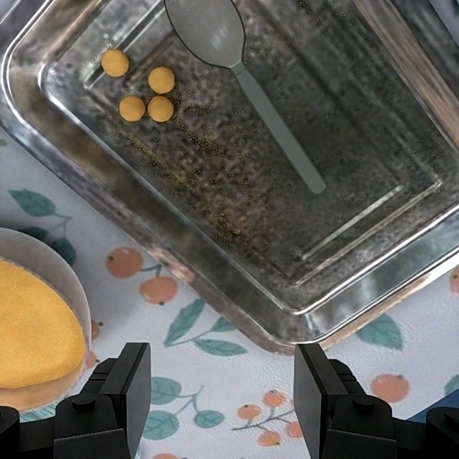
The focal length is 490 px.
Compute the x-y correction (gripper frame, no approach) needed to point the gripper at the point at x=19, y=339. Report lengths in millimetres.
Move the gripper 115mm to the left and 36mm down.
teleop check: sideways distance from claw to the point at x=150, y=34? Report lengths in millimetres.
33mm to the left, roughly.
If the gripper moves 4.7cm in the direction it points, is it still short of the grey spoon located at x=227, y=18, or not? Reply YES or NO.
YES
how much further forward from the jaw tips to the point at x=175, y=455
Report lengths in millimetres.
Roughly 230mm ahead of the tips.
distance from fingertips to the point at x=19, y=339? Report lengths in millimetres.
About 178mm straight-line.
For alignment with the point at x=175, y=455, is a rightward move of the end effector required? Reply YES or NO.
NO
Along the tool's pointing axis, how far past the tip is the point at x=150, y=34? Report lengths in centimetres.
The point at x=150, y=34: 10.5cm.
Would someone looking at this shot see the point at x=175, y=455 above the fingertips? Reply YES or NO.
NO.
